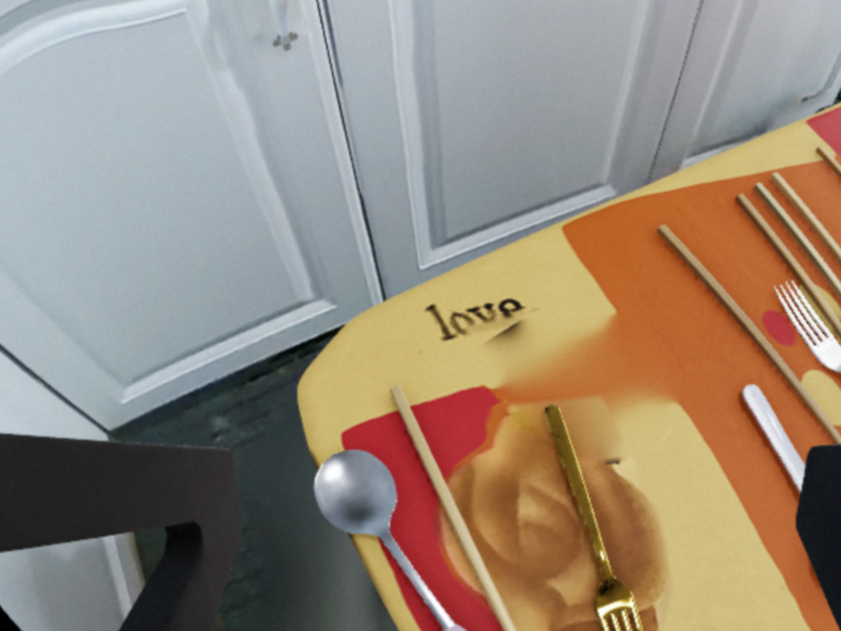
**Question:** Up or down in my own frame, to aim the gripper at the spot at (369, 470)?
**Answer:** Down.

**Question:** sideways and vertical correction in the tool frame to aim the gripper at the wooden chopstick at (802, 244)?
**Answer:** 8.6 inches to the right and 1.4 inches up.

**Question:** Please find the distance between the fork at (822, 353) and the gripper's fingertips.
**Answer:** Approximately 13.4 inches.

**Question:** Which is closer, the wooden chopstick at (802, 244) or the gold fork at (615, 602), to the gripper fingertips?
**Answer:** The gold fork.

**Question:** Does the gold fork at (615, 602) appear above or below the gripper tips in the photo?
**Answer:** Below.

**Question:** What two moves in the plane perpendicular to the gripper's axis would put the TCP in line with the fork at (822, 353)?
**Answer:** 8.3 inches to the right and 1.2 inches down.

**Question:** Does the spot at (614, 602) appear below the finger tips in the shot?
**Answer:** Yes.

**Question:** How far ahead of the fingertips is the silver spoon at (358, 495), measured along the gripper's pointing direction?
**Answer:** Approximately 8.4 inches.

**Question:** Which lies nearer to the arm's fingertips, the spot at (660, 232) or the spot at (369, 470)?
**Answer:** The spot at (369, 470).

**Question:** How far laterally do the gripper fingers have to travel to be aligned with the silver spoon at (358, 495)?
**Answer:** 2.7 inches to the left.

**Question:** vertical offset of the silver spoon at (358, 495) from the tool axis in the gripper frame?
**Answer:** 3.9 inches down.

